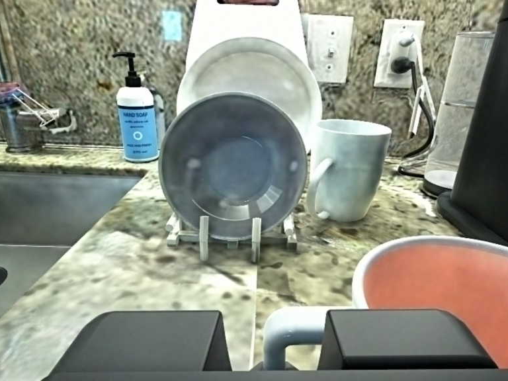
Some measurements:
Input: Where do I need to move, side to side and up and down, to be pointing at the dish near (213, 175)?
Output: 6.5 cm to the left / 1.7 cm up
Input: Where do I need to move, side to side and up and down, to be pointing at the white mug near (345, 143)?
Output: 8.0 cm to the right / 5.1 cm up
Input: Would moving the gripper 40 cm in its pointing direction leave it still before the white mug near (345, 143)? Yes or no?
Output: No
Input: Looking down the gripper's axis, how far ahead of the tips is the dish near (213, 175)?
Output: 23.2 cm
